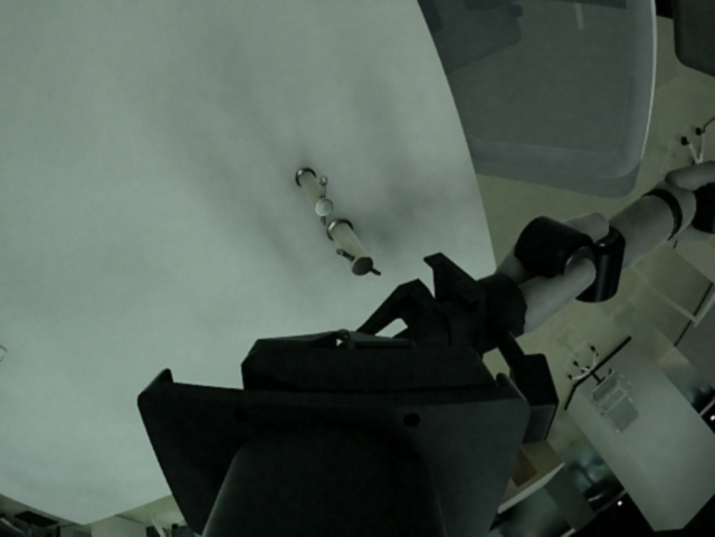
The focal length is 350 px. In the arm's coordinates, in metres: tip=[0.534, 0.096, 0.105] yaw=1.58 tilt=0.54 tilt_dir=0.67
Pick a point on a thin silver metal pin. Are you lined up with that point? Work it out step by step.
Thin silver metal pin: at (303, 176)
Where the gripper would land: (284, 204)
Error right in the picture ≈ 0.017 m
Error up in the picture ≈ 0.029 m
Picture right, in the arm's axes = (cos(yaw), sin(yaw)) = (cos(1.58), sin(1.58)) = (-0.009, 1.000)
Picture up, in the arm's axes = (-sin(yaw), cos(yaw)) = (-1.000, -0.009)
Move = error right · picture right + error up · picture up = 0.017 · (-0.009, 1.000) + 0.029 · (-1.000, -0.009) = (-0.029, 0.017) m
New position = tip + move = (0.534, 0.096) + (-0.029, 0.017) = (0.505, 0.113) m
Distance to move = √((-0.029)² + 0.017²) = 0.034 m
Lined up (within 0.02 m)? 0.034 ≥ 0.02, so no
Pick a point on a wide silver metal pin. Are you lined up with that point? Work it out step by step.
Wide silver metal pin: at (334, 231)
Where the gripper would land: (284, 204)
Error right in the picture ≈ 0.043 m
Error up in the picture ≈ -0.030 m
Picture right, in the arm's axes = (cos(yaw), sin(yaw)) = (cos(1.58), sin(1.58)) = (-0.009, 1.000)
Picture up, in the arm's axes = (-sin(yaw), cos(yaw)) = (-1.000, -0.009)
Move = error right · picture right + error up · picture up = 0.043 · (-0.009, 1.000) + (-0.030) · (-1.000, -0.009) = (0.030, 0.043) m
New position = tip + move = (0.534, 0.096) + (0.030, 0.043) = (0.564, 0.139) m
Distance to move = √(0.030² + 0.043²) = 0.052 m
Lined up (within 0.02 m)? 0.052 ≥ 0.02, so no
